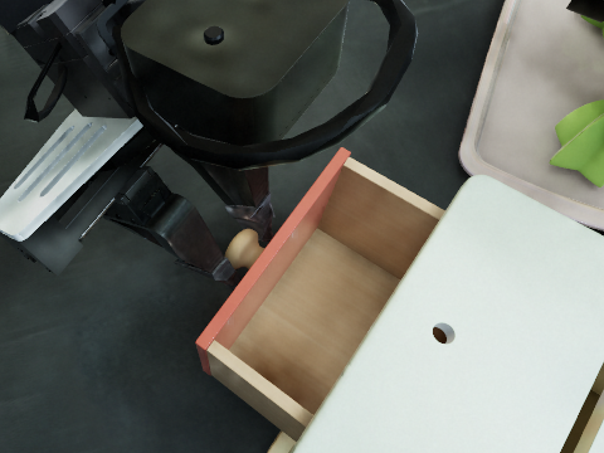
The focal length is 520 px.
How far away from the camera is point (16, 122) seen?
0.346m

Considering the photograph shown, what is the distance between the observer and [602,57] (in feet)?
1.400

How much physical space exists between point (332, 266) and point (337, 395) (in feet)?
0.407

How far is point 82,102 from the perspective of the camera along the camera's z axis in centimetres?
19.3

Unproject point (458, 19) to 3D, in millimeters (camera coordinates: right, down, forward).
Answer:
(110, -157, 431)

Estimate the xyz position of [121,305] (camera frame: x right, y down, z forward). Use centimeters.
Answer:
(-11.3, 5.0, 30.9)

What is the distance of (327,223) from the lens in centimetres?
31.9

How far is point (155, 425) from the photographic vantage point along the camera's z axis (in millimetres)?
287

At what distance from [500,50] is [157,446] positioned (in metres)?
0.346

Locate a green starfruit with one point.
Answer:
(598, 152)

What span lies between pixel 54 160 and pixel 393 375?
0.512 feet

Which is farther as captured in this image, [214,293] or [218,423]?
[214,293]

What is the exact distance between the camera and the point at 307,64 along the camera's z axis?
131 mm

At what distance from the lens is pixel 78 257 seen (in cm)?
31.6

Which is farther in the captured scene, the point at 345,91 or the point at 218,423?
the point at 345,91

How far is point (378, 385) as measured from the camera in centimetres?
21.1

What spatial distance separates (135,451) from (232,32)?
0.244 meters

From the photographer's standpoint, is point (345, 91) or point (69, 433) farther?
point (345, 91)
